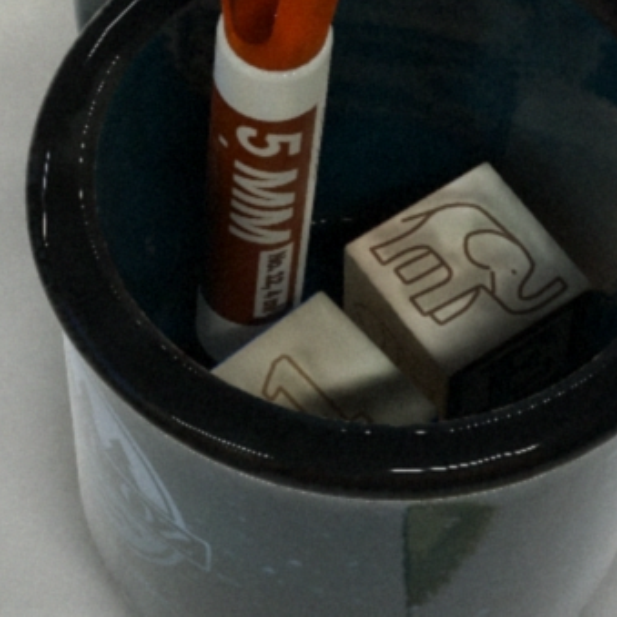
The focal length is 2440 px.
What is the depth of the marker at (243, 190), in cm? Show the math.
Physical span ≈ 1.7 cm
Opposite edges: (206, 187), (312, 197)
Span in the image = sqrt((312 - 206)^2 + (197 - 187)^2) = 106 px
Distance from the camera = focal length * physical span / span in the image = 2440 * 1.7 / 106 = 39.1 cm
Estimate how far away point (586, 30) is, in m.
0.37
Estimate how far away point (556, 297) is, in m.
0.40
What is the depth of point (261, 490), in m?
0.34
